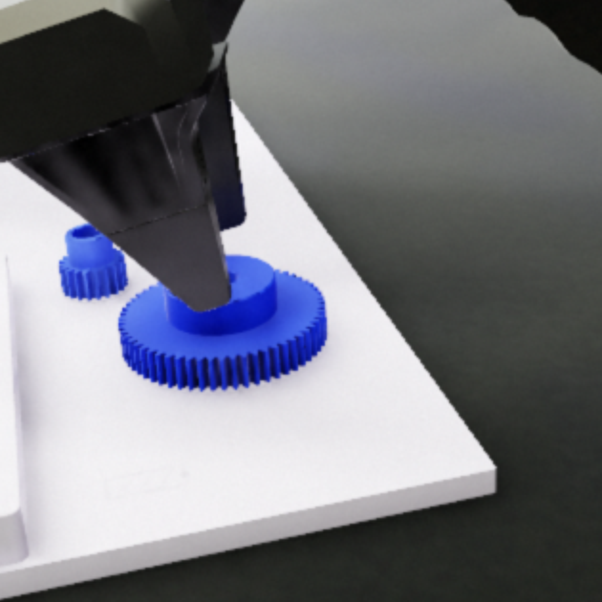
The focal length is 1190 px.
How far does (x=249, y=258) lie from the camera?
0.364m

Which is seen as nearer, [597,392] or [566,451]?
[566,451]

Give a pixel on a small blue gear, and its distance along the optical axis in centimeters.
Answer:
[96,264], 39.0 centimeters

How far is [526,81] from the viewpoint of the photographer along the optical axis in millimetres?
605

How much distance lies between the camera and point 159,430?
1.047 feet

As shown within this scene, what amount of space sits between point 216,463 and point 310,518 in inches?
1.22

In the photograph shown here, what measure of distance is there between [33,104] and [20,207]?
0.801ft

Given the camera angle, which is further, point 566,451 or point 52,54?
point 566,451

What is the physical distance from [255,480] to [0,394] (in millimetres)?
72

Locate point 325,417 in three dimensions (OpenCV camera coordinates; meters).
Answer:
(0.007, 0.031, 0.320)

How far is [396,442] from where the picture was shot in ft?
1.007

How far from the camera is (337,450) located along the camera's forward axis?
1.003 ft

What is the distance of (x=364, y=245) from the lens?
1.433 feet

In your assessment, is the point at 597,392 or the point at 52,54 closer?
the point at 52,54

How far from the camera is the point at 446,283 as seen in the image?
0.404m

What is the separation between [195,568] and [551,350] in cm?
13.5

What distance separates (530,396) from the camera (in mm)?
337

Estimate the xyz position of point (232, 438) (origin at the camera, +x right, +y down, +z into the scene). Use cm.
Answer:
(-1.8, 3.5, 31.4)

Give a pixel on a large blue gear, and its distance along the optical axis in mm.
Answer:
[266, 341], 339 mm
